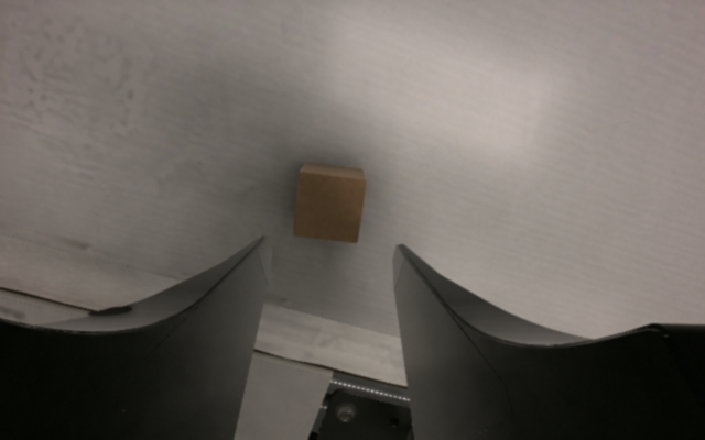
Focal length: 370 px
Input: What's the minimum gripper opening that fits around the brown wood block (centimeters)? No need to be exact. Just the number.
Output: 3
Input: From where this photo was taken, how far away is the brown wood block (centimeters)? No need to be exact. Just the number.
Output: 16
